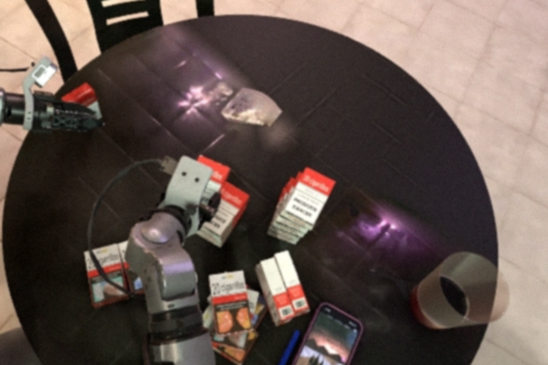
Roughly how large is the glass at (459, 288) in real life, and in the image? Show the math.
True span: about 15.4 cm
Edges: (409, 295), (507, 283)
Apparent span = sqrt((507 - 409)^2 + (295 - 283)^2) = 99 px
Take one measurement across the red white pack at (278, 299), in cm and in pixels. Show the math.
True span: about 9.6 cm
Edges: (264, 260), (286, 322)
Apparent span = sqrt((286 - 264)^2 + (322 - 260)^2) = 66 px
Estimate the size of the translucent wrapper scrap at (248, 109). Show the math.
True span: about 9.6 cm
Edges: (234, 96), (266, 125)
Apparent span = sqrt((266 - 234)^2 + (125 - 96)^2) = 43 px
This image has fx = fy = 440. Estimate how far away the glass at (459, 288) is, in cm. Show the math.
Depth = focal length * true span / apparent span = 440 * 15.4 / 99 = 68.4 cm
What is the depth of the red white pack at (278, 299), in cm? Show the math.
Depth = focal length * true span / apparent span = 440 * 9.6 / 66 = 64.0 cm
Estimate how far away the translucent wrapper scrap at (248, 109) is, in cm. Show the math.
Depth = focal length * true span / apparent span = 440 * 9.6 / 43 = 98.2 cm
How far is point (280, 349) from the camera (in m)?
0.721
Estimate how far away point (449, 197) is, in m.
0.881
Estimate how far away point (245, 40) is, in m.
1.036
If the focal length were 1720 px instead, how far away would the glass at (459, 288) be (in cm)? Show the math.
Depth = focal length * true span / apparent span = 1720 * 15.4 / 99 = 267.6 cm
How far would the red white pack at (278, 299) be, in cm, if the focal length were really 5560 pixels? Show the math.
Depth = focal length * true span / apparent span = 5560 * 9.6 / 66 = 808.7 cm
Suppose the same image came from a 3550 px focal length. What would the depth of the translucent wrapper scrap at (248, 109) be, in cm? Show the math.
Depth = focal length * true span / apparent span = 3550 * 9.6 / 43 = 792.6 cm
